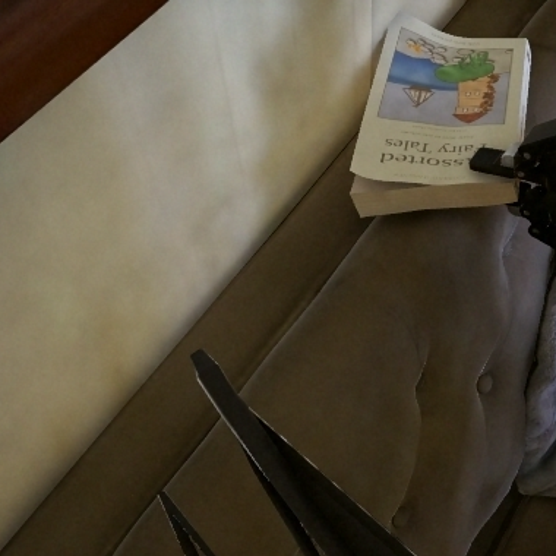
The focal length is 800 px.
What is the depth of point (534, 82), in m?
0.726
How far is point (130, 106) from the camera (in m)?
0.470
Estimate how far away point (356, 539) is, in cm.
35.5
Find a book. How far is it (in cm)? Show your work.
Location: (460, 81)
Edge pixels: (364, 112), (525, 127)
Span in pixels = √((525 - 364)² + (127 - 112)²) = 162 px
Physical span ≈ 13.0 cm
Distance = focal length · physical span / span in pixels = 800 · 13.0 / 162 = 64.2 cm
